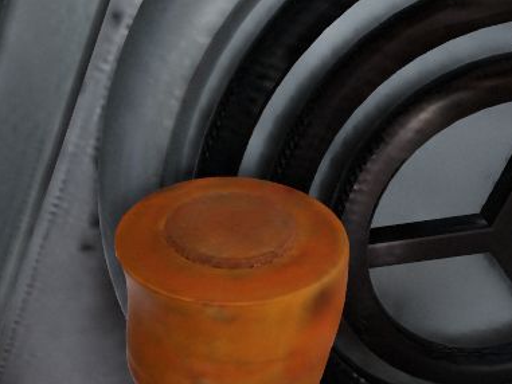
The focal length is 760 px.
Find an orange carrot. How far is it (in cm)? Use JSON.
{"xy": [268, 285], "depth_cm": 9.5}
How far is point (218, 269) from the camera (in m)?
0.10
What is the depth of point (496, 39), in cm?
12.1
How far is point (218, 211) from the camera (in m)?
0.11
